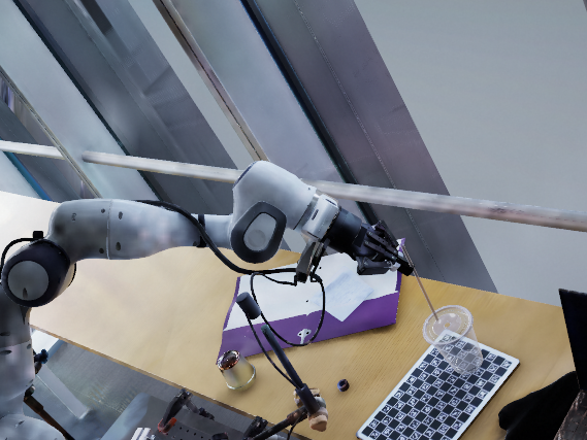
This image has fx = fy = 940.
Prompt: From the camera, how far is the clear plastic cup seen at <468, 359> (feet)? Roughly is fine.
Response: 6

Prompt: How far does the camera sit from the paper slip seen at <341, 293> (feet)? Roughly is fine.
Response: 7

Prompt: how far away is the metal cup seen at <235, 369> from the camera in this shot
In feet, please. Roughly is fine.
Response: 7

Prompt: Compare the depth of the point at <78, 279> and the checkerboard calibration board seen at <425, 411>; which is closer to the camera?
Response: checkerboard calibration board seen at <425, 411>

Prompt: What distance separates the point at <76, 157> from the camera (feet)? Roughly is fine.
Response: 10

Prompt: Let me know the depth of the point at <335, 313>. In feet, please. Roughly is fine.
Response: 7

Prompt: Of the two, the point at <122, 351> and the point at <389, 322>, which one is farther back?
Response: point at <122, 351>

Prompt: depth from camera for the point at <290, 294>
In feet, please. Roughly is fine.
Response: 8

